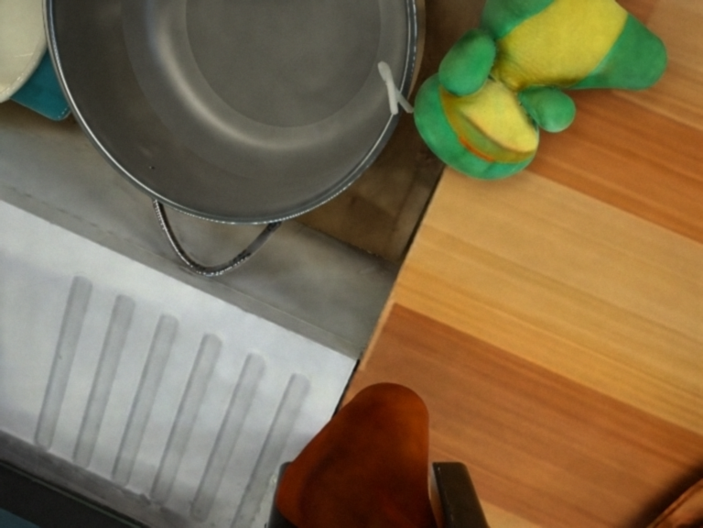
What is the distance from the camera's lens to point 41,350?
0.29 meters

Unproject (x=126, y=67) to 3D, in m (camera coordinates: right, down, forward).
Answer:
(-0.091, -0.079, 0.286)

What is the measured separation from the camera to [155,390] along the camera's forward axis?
282mm

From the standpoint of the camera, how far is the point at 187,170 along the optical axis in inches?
11.07

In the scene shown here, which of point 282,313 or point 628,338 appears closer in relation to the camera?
point 628,338

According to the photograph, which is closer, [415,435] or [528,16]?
[415,435]

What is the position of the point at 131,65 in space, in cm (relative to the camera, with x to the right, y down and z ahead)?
(-9.0, -8.1, 29.0)

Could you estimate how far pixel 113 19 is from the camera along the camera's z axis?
279mm

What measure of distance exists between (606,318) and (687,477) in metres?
0.07

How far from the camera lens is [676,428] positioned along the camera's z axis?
9.61 inches

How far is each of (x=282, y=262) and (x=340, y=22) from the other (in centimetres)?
10.5

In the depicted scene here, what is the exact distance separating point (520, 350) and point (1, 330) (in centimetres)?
20.4

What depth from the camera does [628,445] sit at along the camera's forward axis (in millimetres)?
250

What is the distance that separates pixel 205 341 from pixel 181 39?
5.06 inches

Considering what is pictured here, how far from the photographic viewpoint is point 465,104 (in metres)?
0.19

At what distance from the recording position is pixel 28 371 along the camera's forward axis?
29.1cm

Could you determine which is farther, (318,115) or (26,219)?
(318,115)
